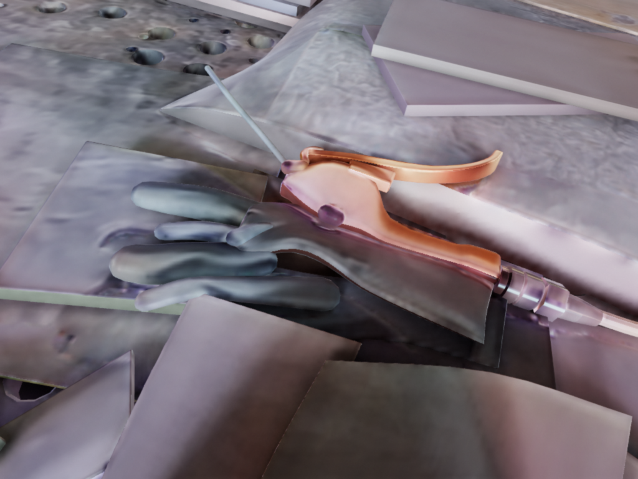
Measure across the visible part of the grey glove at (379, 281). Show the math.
Real span ~ 19.4 cm
Opposite edges: (147, 244), (507, 302)
Span in the image = sqrt((507 - 147)**2 + (302 - 244)**2) = 365 px
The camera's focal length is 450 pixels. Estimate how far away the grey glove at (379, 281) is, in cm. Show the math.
Distance from the camera = focal length * real span / span in the image = 450 * 19.4 / 365 = 23.9 cm
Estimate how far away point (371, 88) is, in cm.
33.6
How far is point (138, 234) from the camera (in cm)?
25.2
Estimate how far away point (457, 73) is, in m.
0.341
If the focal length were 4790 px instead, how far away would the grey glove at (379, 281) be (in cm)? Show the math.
Distance from the camera = focal length * real span / span in the image = 4790 * 19.4 / 365 = 254.6 cm
